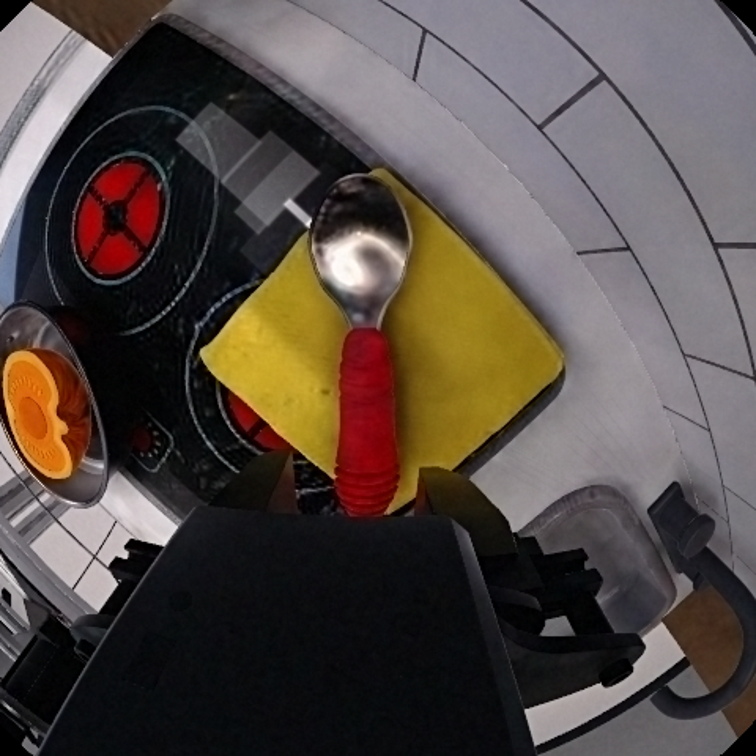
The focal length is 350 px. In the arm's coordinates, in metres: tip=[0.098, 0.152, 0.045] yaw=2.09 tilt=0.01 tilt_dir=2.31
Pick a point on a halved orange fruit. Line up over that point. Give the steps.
Halved orange fruit: at (52, 449)
Going straight down, the gripper lands at: (360, 454)
Gap right in the image ≈ -0.136 m
Gap up in the image ≈ -0.003 m
Image right, in the arm's axes = (cos(yaw), sin(yaw)) = (cos(2.09), sin(2.09)) = (-0.496, 0.868)
Image up, in the arm's axes = (-sin(yaw), cos(yaw)) = (-0.868, -0.496)
Move = gap right × image right + gap up × image up = -0.136 × (-0.496, 0.868) + (-0.003) × (-0.868, -0.496) = (0.070, -0.117) m
New position = tip + move = (0.098, 0.152) + (0.070, -0.117) = (0.168, 0.035) m
Distance to move = √(0.070² + (-0.117)²) = 0.136 m
Lined up to begin with (within 0.02 m)? 0.136 ≥ 0.02, so no
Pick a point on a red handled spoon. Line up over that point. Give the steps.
Red handled spoon: at (366, 213)
Going straight down, the gripper lands at: (360, 454)
Gap right in the image ≈ 0.003 m
Gap up in the image ≈ 0.079 m
Image right, in the arm's axes = (cos(yaw), sin(yaw)) = (cos(2.09), sin(2.09)) = (-0.496, 0.868)
Image up, in the arm's axes = (-sin(yaw), cos(yaw)) = (-0.868, -0.496)
Move = gap right × image right + gap up × image up = 0.003 × (-0.496, 0.868) + 0.079 × (-0.868, -0.496) = (-0.070, -0.037) m
New position = tip + move = (0.098, 0.152) + (-0.070, -0.037) = (0.028, 0.115) m
Distance to move = √((-0.070)² + (-0.037)²) = 0.079 m
Lined up to begin with (within 0.02 m)? 0.079 ≥ 0.02, so no
